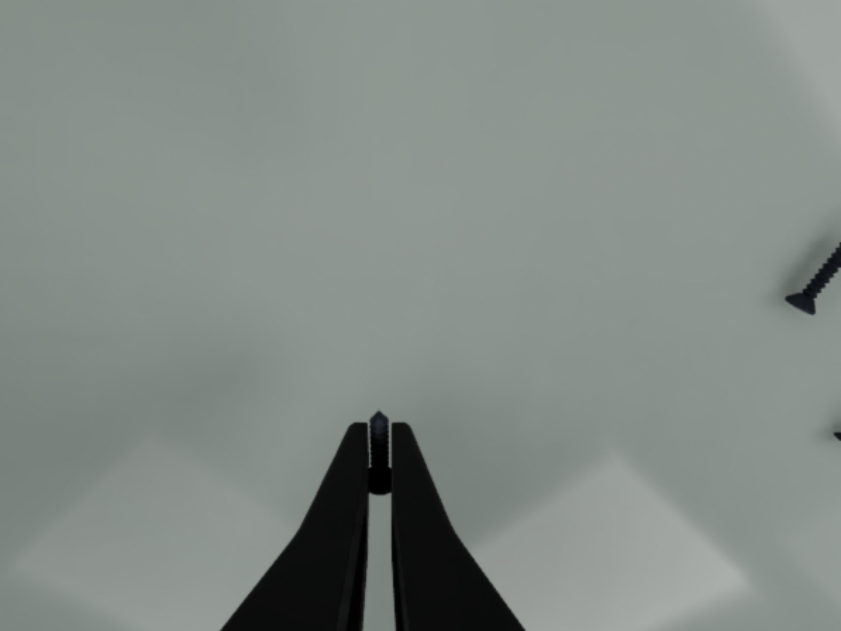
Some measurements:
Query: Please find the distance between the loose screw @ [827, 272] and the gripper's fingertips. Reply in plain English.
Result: From the fingertips, the distance to the loose screw @ [827, 272] comes to 109 mm.
